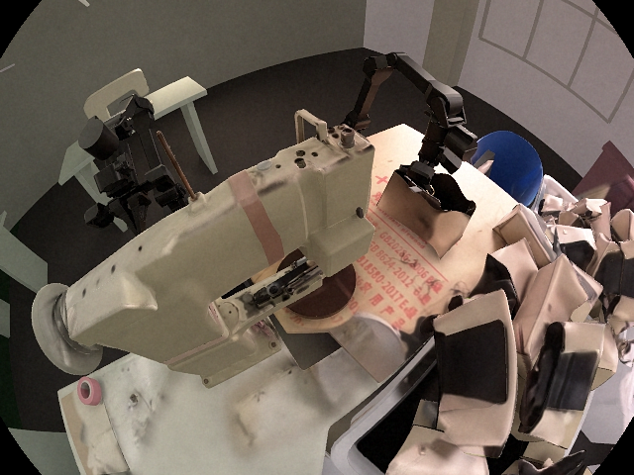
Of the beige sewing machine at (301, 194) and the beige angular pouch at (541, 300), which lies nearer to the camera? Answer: The beige sewing machine
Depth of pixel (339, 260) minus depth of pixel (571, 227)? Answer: -277 mm
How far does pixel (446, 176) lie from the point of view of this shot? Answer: 613 mm
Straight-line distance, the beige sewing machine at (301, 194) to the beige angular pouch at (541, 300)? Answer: 568 mm
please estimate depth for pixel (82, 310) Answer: 176 mm
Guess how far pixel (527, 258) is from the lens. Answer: 502 mm
